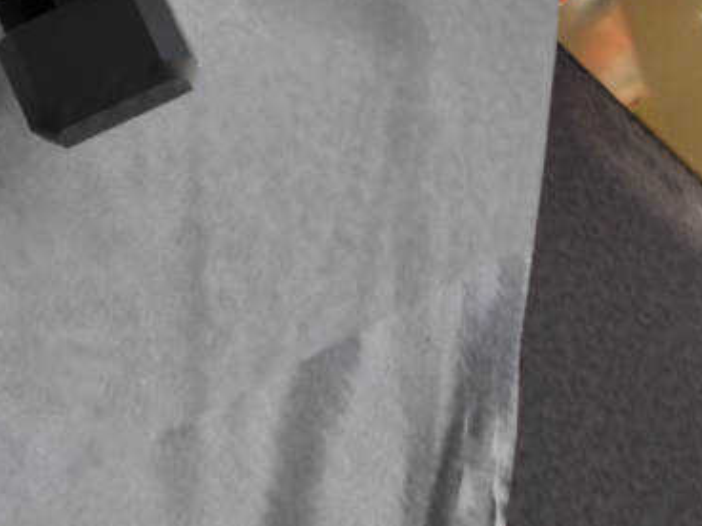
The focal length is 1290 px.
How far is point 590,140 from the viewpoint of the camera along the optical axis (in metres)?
2.468

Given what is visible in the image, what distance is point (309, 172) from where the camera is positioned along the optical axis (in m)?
0.689

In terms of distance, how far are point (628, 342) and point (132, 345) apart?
1.786 meters

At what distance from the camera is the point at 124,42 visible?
450mm

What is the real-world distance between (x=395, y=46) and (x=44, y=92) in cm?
37.9

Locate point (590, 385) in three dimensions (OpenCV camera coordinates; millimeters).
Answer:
(393, 202, 2107)

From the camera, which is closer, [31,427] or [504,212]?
[31,427]

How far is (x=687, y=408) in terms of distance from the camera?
2.289 metres

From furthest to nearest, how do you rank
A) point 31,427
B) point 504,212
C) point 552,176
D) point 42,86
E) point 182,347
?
point 552,176, point 504,212, point 182,347, point 31,427, point 42,86

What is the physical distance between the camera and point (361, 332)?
26.00 inches

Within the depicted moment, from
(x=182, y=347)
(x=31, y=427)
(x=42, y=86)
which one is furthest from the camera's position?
(x=182, y=347)

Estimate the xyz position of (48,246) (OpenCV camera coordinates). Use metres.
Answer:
(-0.126, -0.007, 0.551)

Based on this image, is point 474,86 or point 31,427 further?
point 474,86

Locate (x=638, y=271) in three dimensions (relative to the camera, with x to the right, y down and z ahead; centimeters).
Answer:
(53.5, 1.7, 237.7)

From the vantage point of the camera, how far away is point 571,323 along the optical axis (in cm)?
214.8

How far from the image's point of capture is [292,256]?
652 mm

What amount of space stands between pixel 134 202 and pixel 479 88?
0.320 meters

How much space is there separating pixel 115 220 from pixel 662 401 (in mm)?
1802

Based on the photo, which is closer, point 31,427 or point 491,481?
point 31,427

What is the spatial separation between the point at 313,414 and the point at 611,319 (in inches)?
66.69

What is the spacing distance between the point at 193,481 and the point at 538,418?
4.832ft

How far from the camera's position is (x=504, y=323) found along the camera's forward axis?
751mm

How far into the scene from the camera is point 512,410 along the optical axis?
0.721 m
